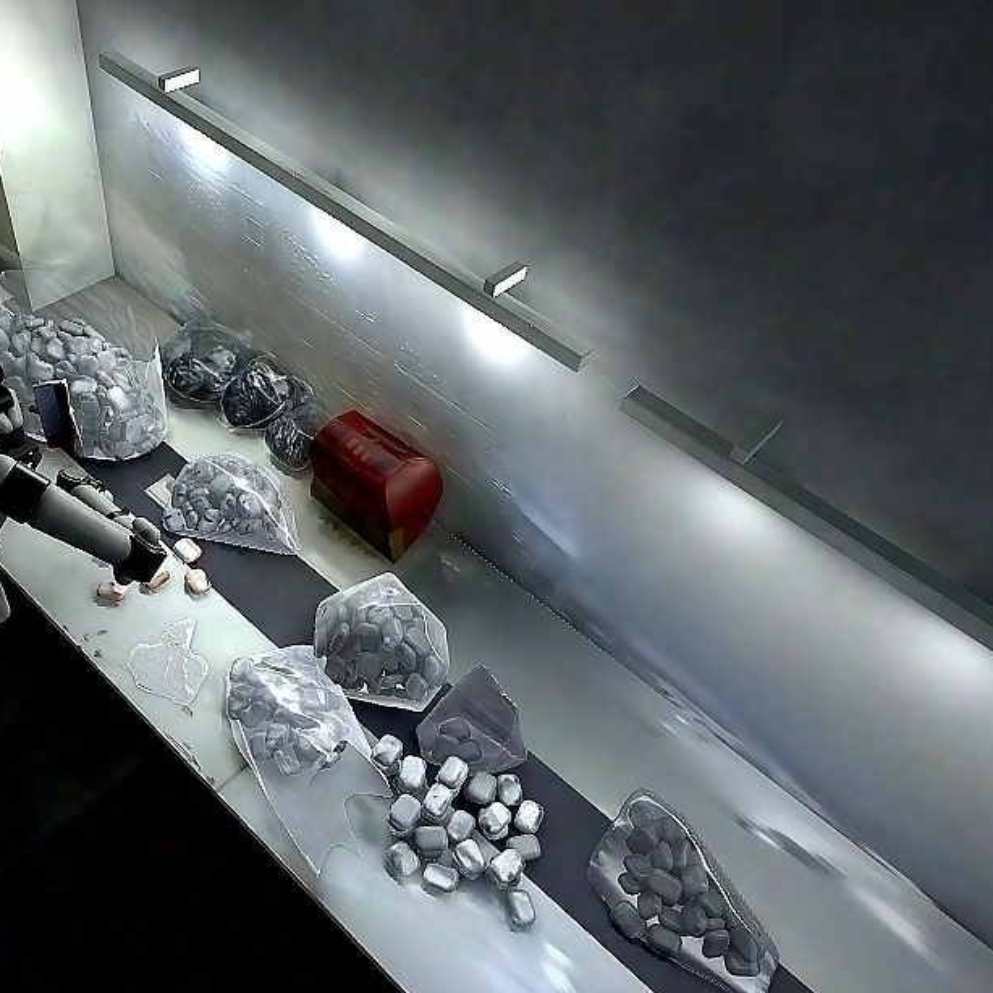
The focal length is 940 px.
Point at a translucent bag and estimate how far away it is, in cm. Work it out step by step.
Pixel: (301, 754)
Opposite edges: (258, 653), (358, 853)
Size in pixels = sqrt((358 - 258)**2 + (853 - 653)**2) = 224 px
Physical size ~ 44.6 cm
Distance from the camera = focal length * physical size / size in pixels = 940 * 44.6 / 224 = 187.2 cm
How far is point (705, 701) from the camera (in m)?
1.920
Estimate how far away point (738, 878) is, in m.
1.769
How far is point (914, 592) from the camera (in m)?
1.312
